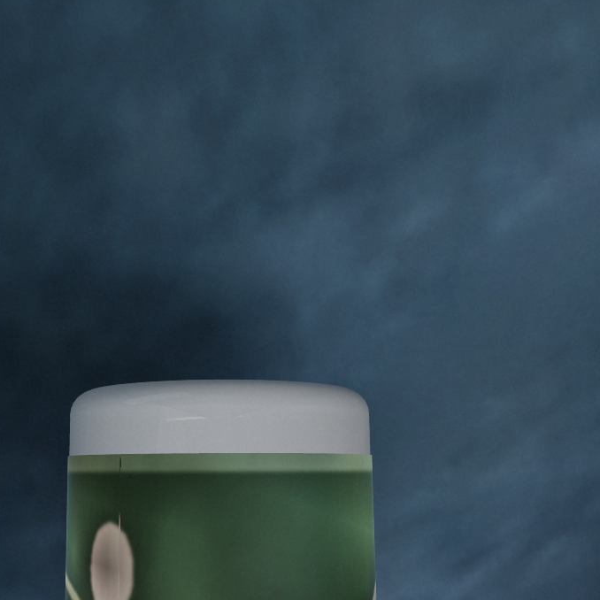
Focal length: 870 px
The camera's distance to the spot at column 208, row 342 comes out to 0.223 m.
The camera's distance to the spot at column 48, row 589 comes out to 0.241 m.
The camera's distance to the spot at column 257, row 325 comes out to 0.223 m.
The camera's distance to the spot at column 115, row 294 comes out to 0.215 m.
